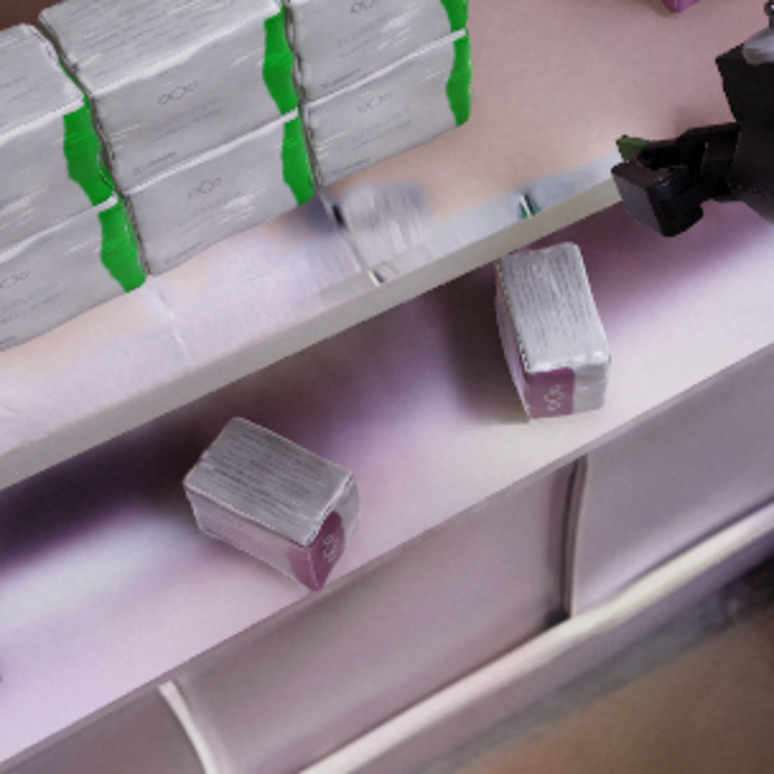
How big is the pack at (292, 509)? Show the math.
Physical size ≈ 11.8 cm
Edges: (198, 459), (351, 541)
Apparent size = √((351 - 198)² + (541 - 459)²) = 174 px
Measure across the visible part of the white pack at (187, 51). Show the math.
Physical size ≈ 9.7 cm
Edges: (89, 98), (282, 6)
Apparent size = √((282 - 89)² + (98 - 6)²) = 214 px
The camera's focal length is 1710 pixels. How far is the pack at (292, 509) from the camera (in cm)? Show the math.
Distance from the camera = focal length × physical size / apparent size = 1710 × 11.8 / 174 = 116.0 cm
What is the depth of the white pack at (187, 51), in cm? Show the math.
Distance from the camera = focal length × physical size / apparent size = 1710 × 9.7 / 214 = 77.5 cm
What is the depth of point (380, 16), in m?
0.824
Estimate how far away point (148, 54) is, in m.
0.767
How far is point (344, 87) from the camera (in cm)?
85.0
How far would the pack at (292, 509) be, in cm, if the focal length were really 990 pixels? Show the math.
Distance from the camera = focal length × physical size / apparent size = 990 × 11.8 / 174 = 67.1 cm
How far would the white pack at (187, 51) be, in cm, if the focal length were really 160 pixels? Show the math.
Distance from the camera = focal length × physical size / apparent size = 160 × 9.7 / 214 = 7.3 cm
